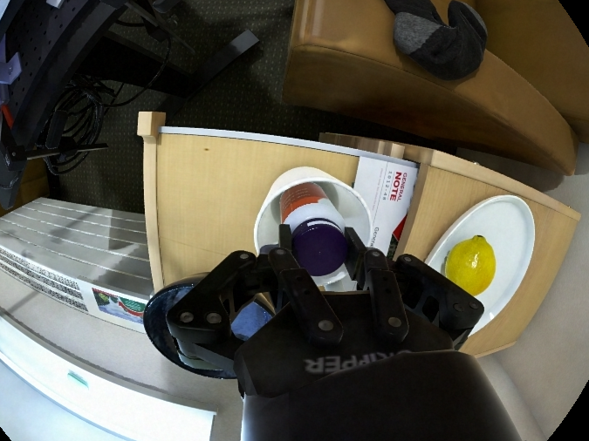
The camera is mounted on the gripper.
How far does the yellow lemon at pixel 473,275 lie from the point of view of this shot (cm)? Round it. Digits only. 21
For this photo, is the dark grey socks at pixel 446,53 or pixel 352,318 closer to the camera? pixel 352,318
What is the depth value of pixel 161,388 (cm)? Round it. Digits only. 35
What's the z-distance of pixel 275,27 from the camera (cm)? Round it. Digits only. 73
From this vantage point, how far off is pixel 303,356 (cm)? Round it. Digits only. 7
